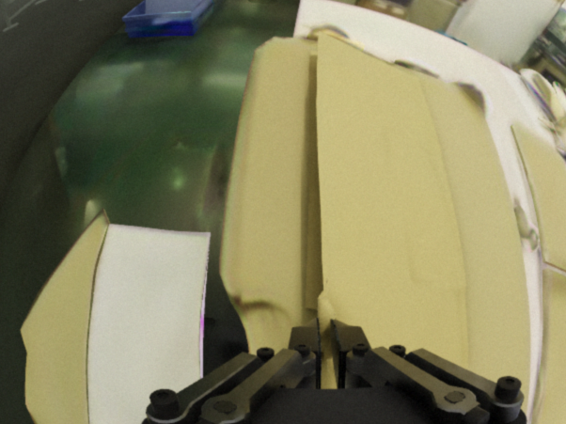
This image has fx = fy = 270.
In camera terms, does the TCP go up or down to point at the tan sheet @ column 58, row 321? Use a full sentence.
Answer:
In image space, the end effector points at the tan sheet @ column 58, row 321 after moving down.
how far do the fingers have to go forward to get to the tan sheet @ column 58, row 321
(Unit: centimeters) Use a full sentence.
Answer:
Looking down the gripper's axis, the fingertips are behind the tan sheet @ column 58, row 321 by 10 centimetres.
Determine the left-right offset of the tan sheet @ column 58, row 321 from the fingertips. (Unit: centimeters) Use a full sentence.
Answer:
The side-to-side move that centers the gripper on the tan sheet @ column 58, row 321 is 38 centimetres left.
